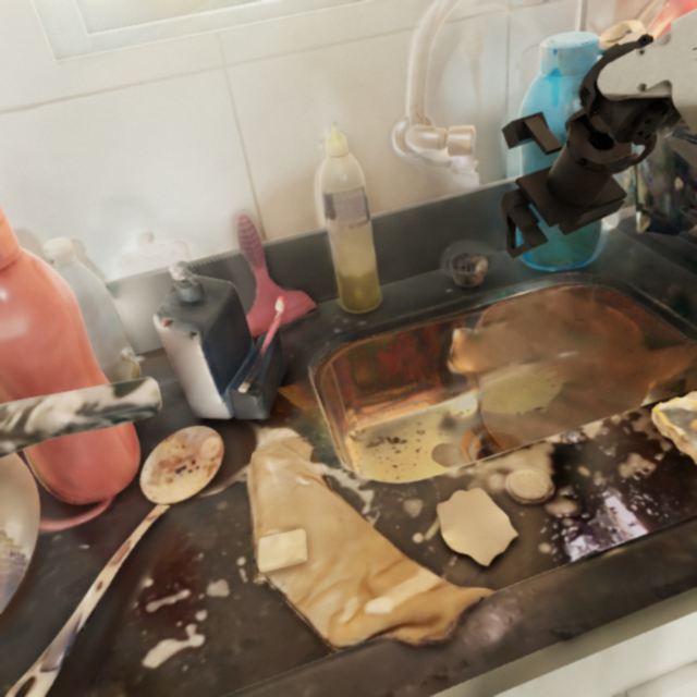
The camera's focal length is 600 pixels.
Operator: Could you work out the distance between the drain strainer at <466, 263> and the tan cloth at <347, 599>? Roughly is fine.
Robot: About 53 centimeters, straight-line.
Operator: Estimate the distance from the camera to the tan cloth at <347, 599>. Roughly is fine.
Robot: Around 50 centimeters.
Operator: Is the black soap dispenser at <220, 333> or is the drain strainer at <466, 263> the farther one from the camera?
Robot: The drain strainer is deeper.
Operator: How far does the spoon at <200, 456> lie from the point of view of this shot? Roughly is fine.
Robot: Roughly 66 centimeters.
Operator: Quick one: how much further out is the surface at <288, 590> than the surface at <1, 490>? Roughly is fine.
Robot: Roughly 13 centimeters farther from the camera.
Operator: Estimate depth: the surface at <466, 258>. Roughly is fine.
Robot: About 91 centimeters from the camera.
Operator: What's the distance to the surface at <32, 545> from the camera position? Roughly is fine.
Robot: Approximately 42 centimeters.
